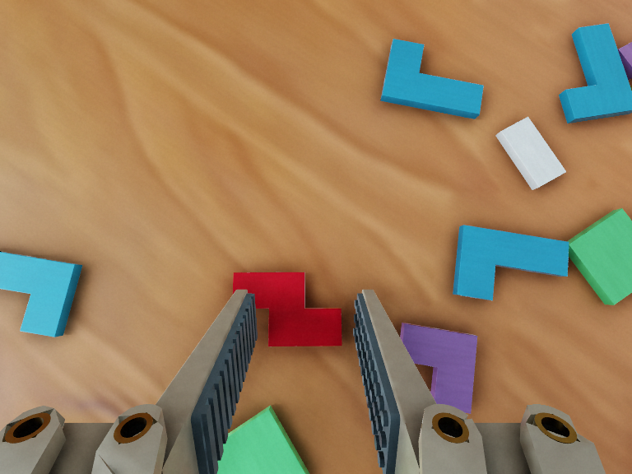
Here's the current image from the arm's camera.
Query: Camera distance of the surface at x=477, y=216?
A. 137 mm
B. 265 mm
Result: A. 137 mm
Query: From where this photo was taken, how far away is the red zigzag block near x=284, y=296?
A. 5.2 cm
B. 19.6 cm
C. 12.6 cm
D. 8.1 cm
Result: C. 12.6 cm
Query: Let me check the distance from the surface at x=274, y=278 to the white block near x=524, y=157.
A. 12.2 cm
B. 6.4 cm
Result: A. 12.2 cm
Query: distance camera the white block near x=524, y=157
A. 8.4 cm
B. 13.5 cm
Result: B. 13.5 cm
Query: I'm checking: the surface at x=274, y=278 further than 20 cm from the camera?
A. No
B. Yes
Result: A. No
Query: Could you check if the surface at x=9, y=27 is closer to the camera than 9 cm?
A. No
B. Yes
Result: A. No
